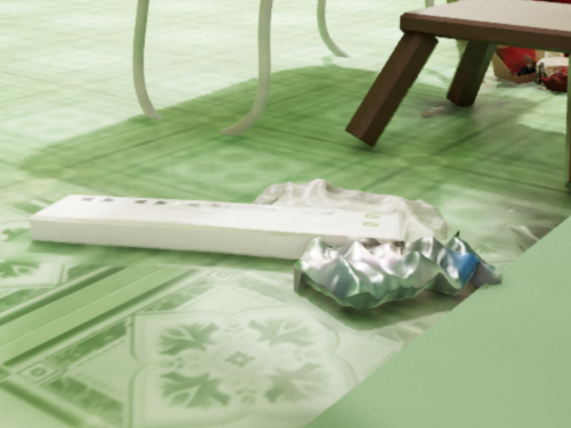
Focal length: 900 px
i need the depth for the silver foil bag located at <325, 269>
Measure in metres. From where the picture was taken, the silver foil bag located at <325, 269> is about 0.74 metres away.
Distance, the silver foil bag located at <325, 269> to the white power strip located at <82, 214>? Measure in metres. Straight-line distance, the silver foil bag located at <325, 269> to the white power strip located at <82, 214>: 0.25 metres.
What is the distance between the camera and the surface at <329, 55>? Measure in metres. The photo places the surface at <329, 55> at a depth of 1.72 metres.
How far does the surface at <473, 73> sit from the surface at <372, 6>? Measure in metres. Taking depth into account, the surface at <372, 6> and the surface at <473, 73> are 1.08 metres apart.
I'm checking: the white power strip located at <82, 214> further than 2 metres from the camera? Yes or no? no
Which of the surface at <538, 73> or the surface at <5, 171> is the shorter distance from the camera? Of the surface at <538, 73> and the surface at <5, 171>, nearest the camera position is the surface at <5, 171>.
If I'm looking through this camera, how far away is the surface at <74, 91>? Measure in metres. The camera is separated from the surface at <74, 91> by 1.41 metres.
